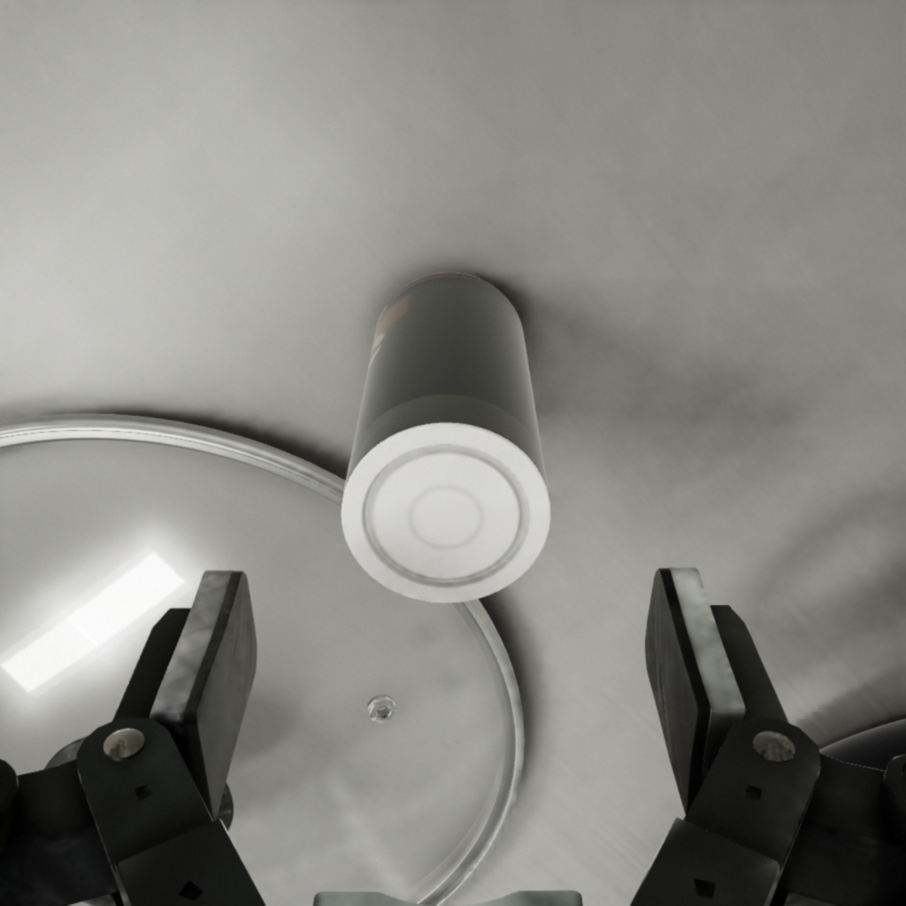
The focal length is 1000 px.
From the fingertips, the distance to the dark cylindrical container seen at <482, 351> comes to 5.8 centimetres.
In the wrist camera view, aligning the jaws with the spot at <606, 815> takes a move of 5.6 centimetres to the right and 18.3 centimetres down.
To be in line with the spot at <728, 254>, the fingertips should slide 7.3 centimetres to the right.
In the left-right direction, the spot at <338, 59> is displaced from the claw by 2.7 centimetres to the left.
